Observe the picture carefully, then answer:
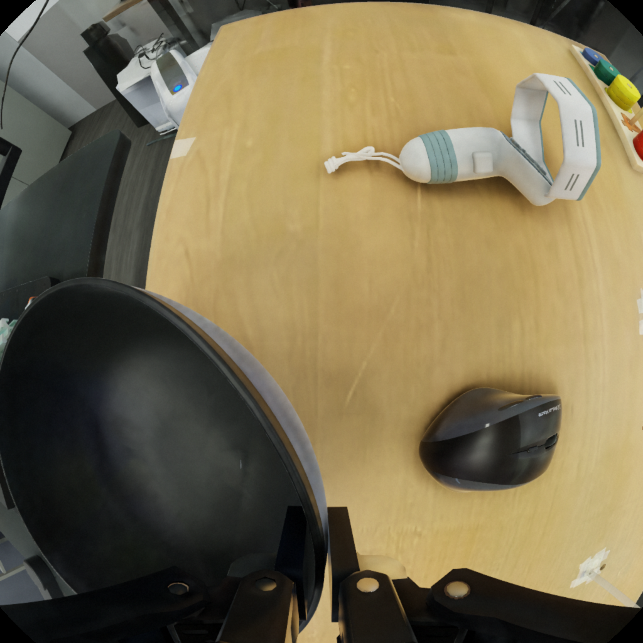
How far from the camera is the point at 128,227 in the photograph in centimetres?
112.2

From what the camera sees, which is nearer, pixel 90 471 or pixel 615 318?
pixel 90 471

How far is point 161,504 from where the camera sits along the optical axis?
0.144 m

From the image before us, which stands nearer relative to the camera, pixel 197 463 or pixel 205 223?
pixel 197 463

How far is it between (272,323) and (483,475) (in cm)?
16.4

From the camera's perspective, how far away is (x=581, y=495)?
146mm

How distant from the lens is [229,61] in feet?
0.772

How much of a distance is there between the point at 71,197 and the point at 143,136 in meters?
1.498

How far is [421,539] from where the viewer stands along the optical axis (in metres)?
0.166

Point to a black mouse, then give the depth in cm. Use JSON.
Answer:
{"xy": [466, 449], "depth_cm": 14.2}

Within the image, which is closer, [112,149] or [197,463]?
[197,463]

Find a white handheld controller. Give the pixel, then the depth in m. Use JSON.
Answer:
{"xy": [576, 113], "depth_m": 0.090}

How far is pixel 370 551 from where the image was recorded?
0.560ft

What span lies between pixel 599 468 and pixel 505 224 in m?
0.218

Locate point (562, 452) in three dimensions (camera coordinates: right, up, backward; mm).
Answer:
(182, -98, -155)

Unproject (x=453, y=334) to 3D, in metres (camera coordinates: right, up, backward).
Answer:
(0.085, -0.008, -0.178)

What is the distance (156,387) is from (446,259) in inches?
7.82

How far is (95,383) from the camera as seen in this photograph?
14.0 centimetres

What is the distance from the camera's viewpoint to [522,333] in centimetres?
17.0
